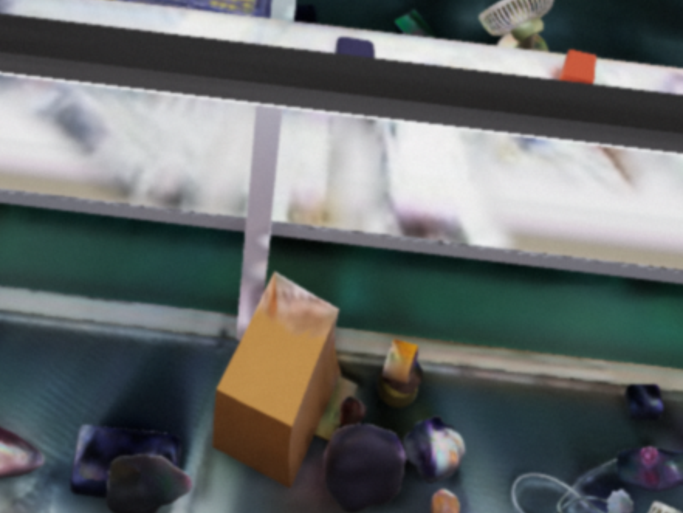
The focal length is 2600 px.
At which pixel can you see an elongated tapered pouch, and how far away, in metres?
[0, 445], 4.555 metres

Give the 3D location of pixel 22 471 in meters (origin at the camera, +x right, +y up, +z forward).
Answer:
(-0.560, -0.378, 4.555)

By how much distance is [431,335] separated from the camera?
15.591ft

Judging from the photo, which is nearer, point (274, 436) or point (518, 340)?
point (274, 436)

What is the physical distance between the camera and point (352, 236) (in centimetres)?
440.9

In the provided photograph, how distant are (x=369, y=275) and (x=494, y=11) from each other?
0.57m

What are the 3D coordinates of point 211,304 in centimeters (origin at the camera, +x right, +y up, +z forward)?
(-23.8, -8.8, 474.9)

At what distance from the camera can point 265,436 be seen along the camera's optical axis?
442.3 cm

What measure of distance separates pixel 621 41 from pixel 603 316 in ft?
1.99

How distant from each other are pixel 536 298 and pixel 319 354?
57.0 cm

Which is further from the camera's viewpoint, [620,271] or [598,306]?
[598,306]

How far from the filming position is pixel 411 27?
5051 millimetres

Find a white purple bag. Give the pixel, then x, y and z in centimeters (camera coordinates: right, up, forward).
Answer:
[428, 453], at (15.3, -34.6, 457.5)

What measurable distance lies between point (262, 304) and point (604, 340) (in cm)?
70.8

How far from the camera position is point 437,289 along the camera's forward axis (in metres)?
4.80

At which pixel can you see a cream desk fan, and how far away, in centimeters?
(518, 37), 487.9 centimeters

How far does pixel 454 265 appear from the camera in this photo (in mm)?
4822

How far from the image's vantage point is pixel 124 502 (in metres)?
4.48

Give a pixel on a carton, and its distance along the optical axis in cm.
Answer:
[278, 349], 440.0 cm

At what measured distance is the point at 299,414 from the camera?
4411mm
